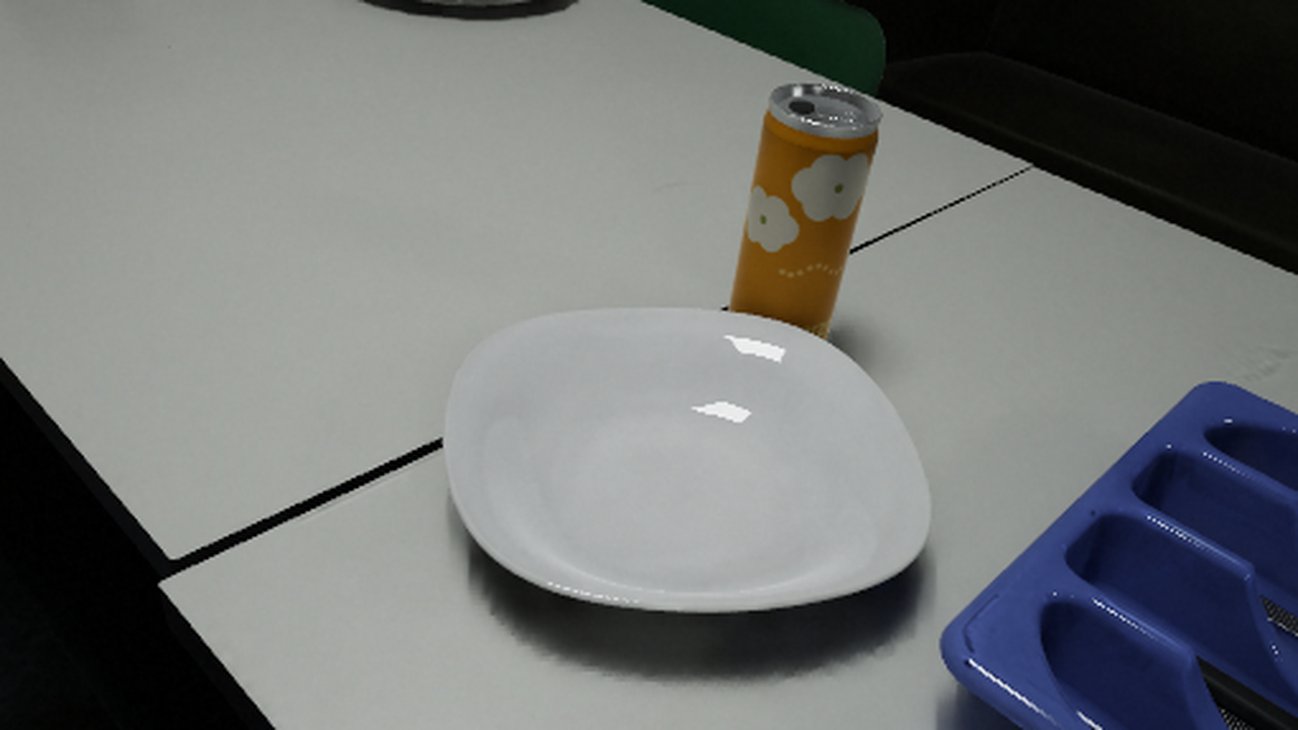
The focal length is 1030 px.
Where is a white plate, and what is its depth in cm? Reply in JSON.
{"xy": [662, 436], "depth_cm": 51.5}
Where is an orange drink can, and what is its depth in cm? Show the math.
Location: (820, 181)
Edges: (771, 320), (832, 87)
Span in pixels = √((832 - 771)² + (320 - 87)²) = 241 px
Actual span ≈ 12.2 cm
Depth = focal length × actual span / span in pixels = 1030 × 12.2 / 241 = 52.1 cm
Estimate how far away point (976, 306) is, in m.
0.666
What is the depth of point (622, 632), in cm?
41.8
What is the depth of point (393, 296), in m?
0.594
